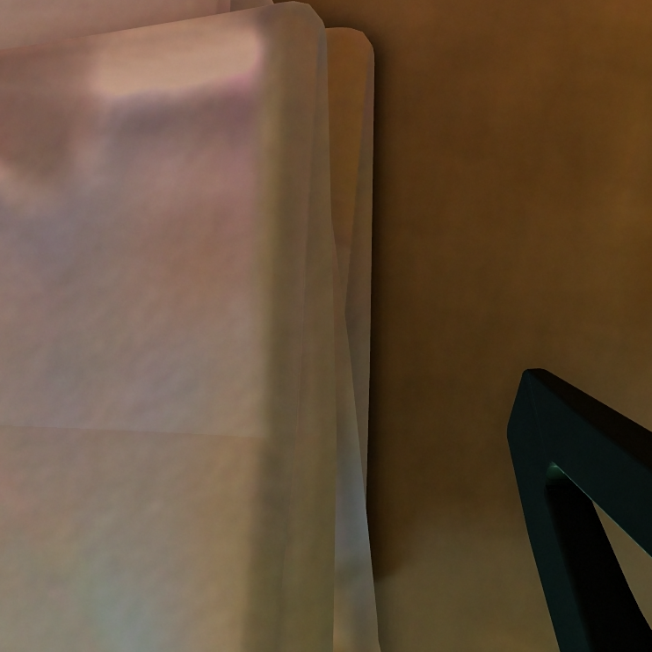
<question>What is the projected distance from the fingertips to pixel column 170, row 147 along the approach direction, in millimeters? Tell me briefly.</question>
<answer>45 millimeters more.</answer>
<question>Tell me how much farther the gripper must advance to line up with pixel column 336, row 104. I need it in millimeters. Tell me briefly.</question>
<answer>Around 76 millimeters forward.</answer>
<question>How far to the left or right of where the gripper is pointing is pixel column 336, row 104, in millimeters? Tell me briefly.</question>
<answer>Approximately 24 millimeters to the right.</answer>
<question>Need the left-right offset of pixel column 170, row 147 wrt the fingertips. I need it in millimeters. Tell me briefly.</question>
<answer>About 11 millimeters to the left.</answer>
